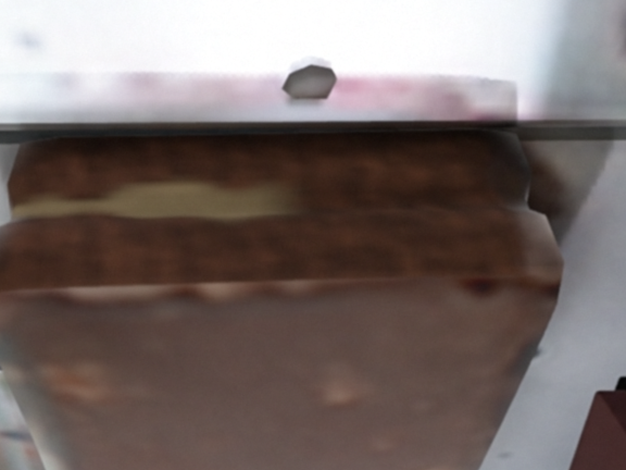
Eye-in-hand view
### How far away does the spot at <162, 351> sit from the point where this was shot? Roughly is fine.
roughly 0.07 m

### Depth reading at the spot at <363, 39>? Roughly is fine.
roughly 0.06 m

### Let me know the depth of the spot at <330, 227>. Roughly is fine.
roughly 0.07 m

